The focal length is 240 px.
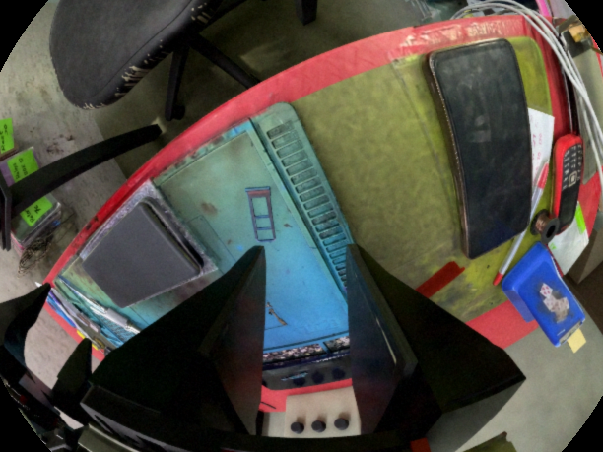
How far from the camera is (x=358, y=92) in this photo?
0.119 metres

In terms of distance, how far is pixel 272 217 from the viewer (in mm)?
158

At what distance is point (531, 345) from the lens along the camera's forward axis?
0.269m

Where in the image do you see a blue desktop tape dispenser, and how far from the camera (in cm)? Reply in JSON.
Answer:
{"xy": [537, 293], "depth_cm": 14.7}

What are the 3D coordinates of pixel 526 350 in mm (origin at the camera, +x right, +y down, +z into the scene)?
(452, 253, 270)

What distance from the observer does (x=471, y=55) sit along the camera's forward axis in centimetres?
8.7

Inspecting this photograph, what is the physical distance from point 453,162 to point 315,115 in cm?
9.3

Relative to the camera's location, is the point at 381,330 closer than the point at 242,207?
Yes

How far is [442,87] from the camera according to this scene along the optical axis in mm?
101

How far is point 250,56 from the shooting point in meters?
0.568

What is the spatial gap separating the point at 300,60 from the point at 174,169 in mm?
630

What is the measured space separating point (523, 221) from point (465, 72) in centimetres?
13.9

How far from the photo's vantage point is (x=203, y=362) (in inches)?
1.65

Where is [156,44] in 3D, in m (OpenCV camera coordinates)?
(-0.228, -0.281, 0.240)

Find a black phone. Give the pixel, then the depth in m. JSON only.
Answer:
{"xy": [495, 188], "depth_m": 0.129}

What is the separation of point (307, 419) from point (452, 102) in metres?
0.437

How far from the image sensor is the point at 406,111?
0.401 ft

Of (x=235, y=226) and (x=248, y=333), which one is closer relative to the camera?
(x=248, y=333)

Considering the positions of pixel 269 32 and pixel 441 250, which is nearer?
pixel 441 250

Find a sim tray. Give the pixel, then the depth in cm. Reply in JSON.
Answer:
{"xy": [257, 192], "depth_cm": 14.9}
